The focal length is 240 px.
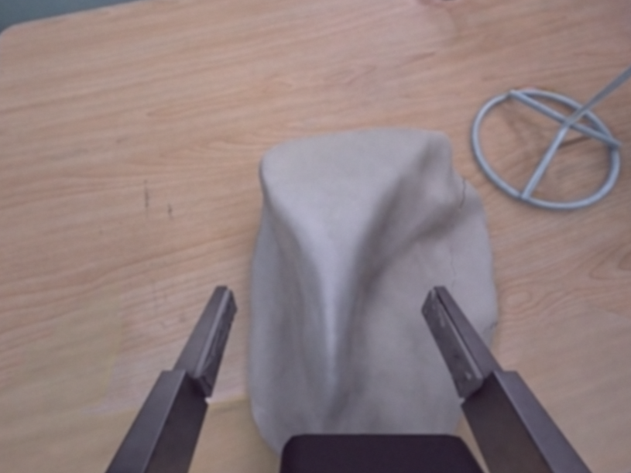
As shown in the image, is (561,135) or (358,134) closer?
(358,134)

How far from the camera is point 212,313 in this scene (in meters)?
0.090

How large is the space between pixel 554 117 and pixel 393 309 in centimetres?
24.6

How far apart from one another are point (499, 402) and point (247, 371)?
0.159 metres

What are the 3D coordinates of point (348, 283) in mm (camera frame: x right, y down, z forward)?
(13, 19, 96)

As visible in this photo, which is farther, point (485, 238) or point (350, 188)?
point (485, 238)

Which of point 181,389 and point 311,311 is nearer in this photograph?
point 181,389

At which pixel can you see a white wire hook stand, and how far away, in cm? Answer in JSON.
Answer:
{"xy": [601, 128], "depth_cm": 26.2}

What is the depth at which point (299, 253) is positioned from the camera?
0.349 feet

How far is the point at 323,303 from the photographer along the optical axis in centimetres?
9.2

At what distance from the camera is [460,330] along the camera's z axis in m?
0.086

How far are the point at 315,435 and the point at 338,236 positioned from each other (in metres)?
0.075

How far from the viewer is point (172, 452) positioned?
0.191ft

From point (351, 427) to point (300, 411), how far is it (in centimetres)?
2.9

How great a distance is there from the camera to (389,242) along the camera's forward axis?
14.3 centimetres

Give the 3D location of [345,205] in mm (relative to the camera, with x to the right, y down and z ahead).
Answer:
(13, -12, 103)

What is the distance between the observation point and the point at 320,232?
9.9cm

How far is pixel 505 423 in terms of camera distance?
0.204 ft
